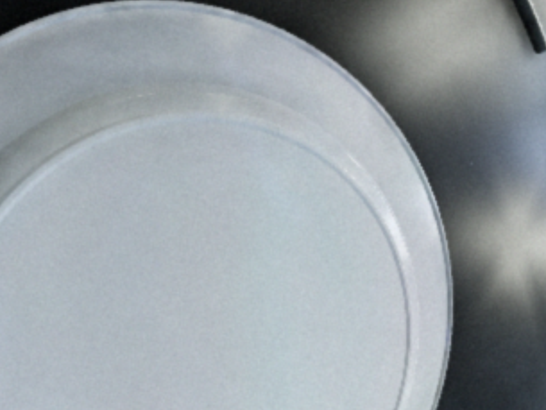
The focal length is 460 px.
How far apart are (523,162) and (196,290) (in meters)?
0.17

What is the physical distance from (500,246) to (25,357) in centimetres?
17.7

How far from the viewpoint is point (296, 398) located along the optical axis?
109 millimetres

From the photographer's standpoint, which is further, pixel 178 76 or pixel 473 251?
pixel 473 251

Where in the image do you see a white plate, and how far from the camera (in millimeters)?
(81, 280), 85 millimeters

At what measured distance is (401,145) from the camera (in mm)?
145

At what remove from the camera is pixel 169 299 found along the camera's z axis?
0.308 feet

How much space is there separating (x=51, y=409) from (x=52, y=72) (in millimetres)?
72

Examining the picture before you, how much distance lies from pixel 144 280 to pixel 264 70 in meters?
0.06

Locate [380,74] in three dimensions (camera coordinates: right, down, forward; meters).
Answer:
(0.036, -0.043, 0.146)

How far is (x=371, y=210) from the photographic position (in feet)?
0.41

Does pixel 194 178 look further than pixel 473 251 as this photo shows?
No

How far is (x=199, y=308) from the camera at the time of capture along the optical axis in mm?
97

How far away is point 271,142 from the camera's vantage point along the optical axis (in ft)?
0.36

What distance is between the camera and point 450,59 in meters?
0.17

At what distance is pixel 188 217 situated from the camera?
0.319 feet

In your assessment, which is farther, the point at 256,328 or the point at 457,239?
the point at 457,239

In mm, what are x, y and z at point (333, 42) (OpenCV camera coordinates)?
(20, -50, 137)
